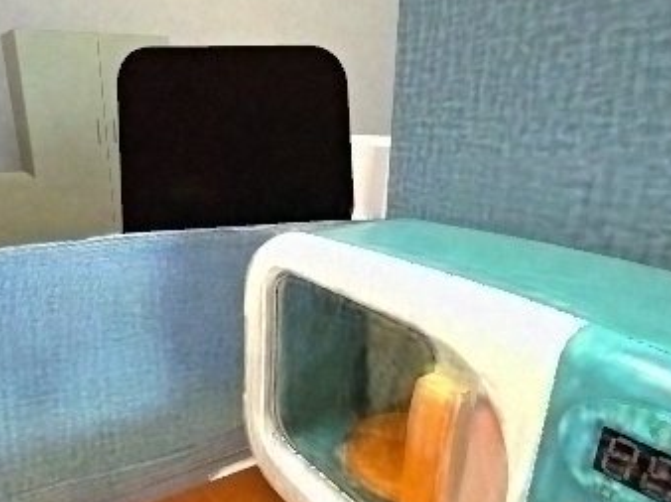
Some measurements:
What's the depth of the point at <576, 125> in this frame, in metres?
Roughly 0.262 m from the viewpoint.
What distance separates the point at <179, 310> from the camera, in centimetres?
Maybe 41.8 cm.
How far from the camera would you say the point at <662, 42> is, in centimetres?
The point at <662, 42> sits about 23.8 cm away.
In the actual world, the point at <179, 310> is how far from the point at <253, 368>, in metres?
Roughly 0.165 m.
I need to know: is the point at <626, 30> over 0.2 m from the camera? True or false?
True
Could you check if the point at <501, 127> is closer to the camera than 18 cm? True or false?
False
